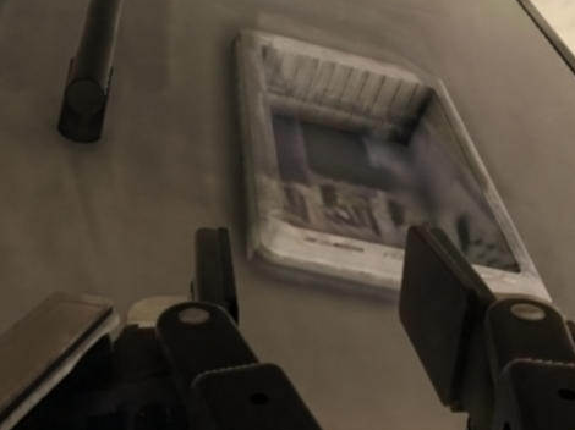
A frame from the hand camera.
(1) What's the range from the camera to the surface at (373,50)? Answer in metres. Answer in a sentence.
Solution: In this image, the depth of the surface at (373,50) is roughly 0.443m.
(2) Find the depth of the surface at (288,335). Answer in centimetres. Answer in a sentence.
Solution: Along the camera's viewing axis, the surface at (288,335) is 23.9cm out.
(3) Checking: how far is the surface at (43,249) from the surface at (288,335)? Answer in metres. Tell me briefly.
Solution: Straight-line distance, the surface at (43,249) to the surface at (288,335): 0.076m.
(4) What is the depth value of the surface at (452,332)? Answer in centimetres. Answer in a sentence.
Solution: The range from the camera to the surface at (452,332) is 14.5cm.
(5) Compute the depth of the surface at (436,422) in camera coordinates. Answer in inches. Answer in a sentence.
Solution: The distance between the lens and the surface at (436,422) is 9.1in.
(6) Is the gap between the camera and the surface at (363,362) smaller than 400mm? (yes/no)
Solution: yes
